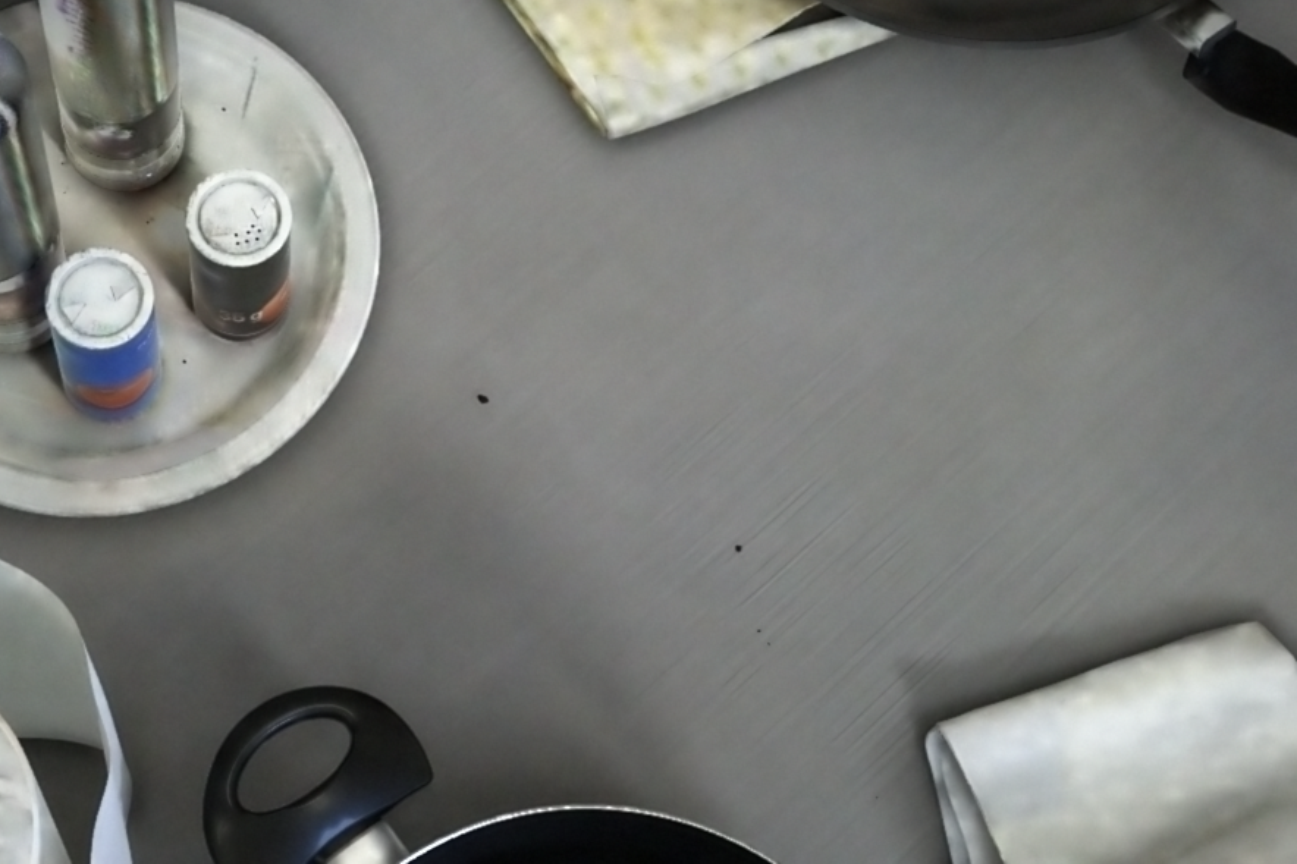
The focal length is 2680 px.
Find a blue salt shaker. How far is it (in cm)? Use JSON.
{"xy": [113, 308], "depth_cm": 101.0}
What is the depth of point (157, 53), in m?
1.023
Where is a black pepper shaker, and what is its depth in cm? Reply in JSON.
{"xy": [248, 279], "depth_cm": 103.6}
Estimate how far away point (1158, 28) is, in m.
1.204
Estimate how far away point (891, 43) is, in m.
1.189
